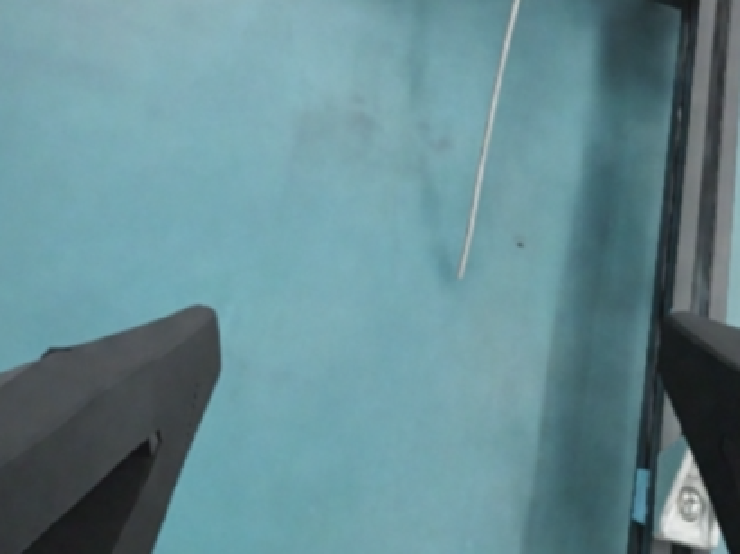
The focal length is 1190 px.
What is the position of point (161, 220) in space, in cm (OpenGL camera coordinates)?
(-7.1, 1.9, -41.0)

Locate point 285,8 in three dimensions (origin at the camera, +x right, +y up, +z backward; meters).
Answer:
(-0.033, 0.104, -0.460)

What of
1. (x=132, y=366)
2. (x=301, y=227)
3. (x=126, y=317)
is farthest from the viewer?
(x=301, y=227)

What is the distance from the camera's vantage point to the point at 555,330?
16.55 inches

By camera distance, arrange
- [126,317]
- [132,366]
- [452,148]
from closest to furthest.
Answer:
[132,366] → [126,317] → [452,148]

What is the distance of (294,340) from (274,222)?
0.045m

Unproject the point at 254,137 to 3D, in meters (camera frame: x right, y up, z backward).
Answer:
(-0.041, 0.050, -0.431)

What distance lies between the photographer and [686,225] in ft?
1.325

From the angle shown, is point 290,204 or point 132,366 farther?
point 290,204

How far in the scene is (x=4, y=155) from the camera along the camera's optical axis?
1.343 ft

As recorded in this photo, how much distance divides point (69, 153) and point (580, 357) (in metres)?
0.191

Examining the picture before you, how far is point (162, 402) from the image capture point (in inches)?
5.94

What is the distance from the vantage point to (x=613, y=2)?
495 mm

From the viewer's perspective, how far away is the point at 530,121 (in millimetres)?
459

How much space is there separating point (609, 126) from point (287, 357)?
16.4 centimetres

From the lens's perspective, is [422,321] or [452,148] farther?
[452,148]

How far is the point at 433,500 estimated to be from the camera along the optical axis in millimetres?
384

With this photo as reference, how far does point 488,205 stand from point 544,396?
0.248 feet

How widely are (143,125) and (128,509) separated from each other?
29.7cm

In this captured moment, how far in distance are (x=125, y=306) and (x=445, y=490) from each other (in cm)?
12.0

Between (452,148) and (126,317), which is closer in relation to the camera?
(126,317)

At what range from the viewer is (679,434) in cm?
36.8

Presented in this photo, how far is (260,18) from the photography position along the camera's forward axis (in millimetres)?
455
